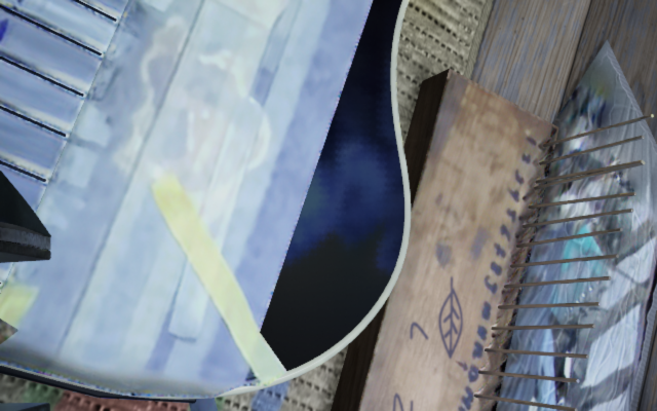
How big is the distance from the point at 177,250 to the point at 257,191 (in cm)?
3.2

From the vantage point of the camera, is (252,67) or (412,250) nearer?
(252,67)

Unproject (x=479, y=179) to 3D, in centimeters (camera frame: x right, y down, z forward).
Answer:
(7.3, -1.3, 37.8)

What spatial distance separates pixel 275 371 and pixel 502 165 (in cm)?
19.4

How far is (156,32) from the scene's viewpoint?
234 millimetres

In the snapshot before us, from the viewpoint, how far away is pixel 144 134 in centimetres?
22.8

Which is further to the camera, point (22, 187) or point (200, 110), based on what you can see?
point (200, 110)

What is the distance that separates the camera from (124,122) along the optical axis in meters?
0.226

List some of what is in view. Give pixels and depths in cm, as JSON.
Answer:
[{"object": "wooden fret wire holder board", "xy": [461, 197], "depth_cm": 37.2}]

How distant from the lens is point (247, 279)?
0.237 meters

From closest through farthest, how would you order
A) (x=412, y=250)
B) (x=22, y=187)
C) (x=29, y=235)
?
(x=29, y=235) < (x=22, y=187) < (x=412, y=250)

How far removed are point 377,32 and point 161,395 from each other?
0.141 meters

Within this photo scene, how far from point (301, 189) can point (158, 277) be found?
0.177 ft

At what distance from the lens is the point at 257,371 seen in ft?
0.770

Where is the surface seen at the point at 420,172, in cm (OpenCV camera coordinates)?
(4.3, -1.6, 36.3)

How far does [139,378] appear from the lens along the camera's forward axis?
21.8cm

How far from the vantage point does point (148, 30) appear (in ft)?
0.763

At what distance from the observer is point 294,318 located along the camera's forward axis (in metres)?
0.243
